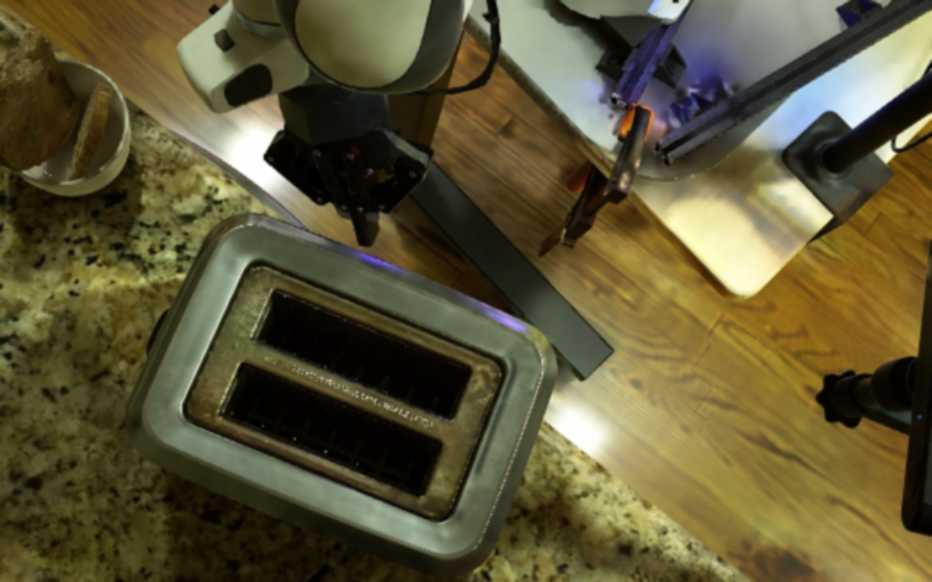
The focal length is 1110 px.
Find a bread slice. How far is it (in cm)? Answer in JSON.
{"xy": [37, 73], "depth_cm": 81.3}
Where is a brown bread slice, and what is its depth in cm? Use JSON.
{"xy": [83, 149], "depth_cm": 85.8}
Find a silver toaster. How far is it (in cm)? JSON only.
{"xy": [326, 392], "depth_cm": 74.3}
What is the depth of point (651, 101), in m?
1.055
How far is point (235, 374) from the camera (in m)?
0.739
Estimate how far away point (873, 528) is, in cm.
190.9
